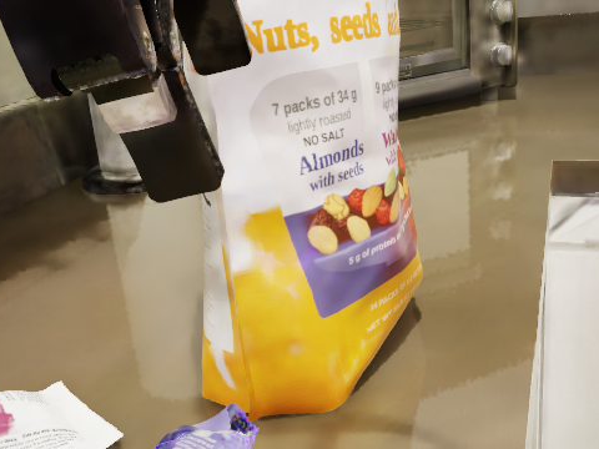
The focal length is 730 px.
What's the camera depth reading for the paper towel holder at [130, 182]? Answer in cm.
88.8 centimetres
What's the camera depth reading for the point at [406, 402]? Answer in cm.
42.0 centimetres
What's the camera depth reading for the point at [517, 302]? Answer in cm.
52.6 centimetres
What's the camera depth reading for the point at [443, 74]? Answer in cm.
114.5 centimetres
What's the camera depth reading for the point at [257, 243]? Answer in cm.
38.2 centimetres
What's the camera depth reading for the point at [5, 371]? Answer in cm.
49.3 centimetres
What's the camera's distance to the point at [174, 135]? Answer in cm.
19.3 centimetres
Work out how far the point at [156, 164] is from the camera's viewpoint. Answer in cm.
19.8 centimetres
